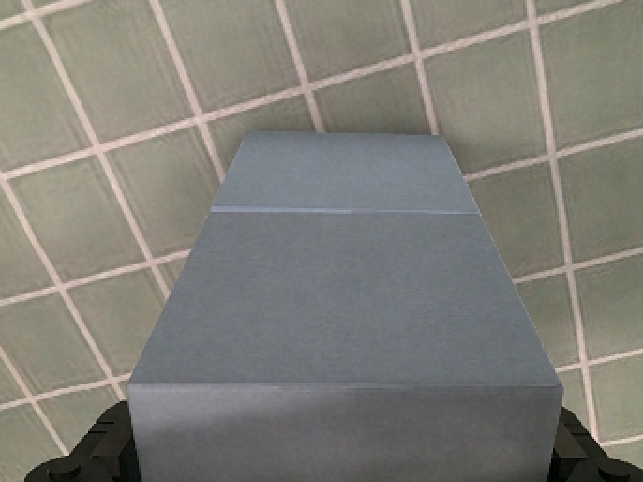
the blue cube at pixel (405, 182) depth - 18.3 cm
range delta the surface at (330, 34) minus the surface at (162, 381) - 11.0 cm
farther target (the surface at (589, 85), the surface at (231, 207)) - The surface at (589, 85)
Euclidean distance the blue cube at pixel (405, 182) to the surface at (120, 158) - 11.0 cm
the surface at (347, 134) vs the surface at (282, 205) depth delta - 5.9 cm
the surface at (120, 158) camera range - 23.4 cm
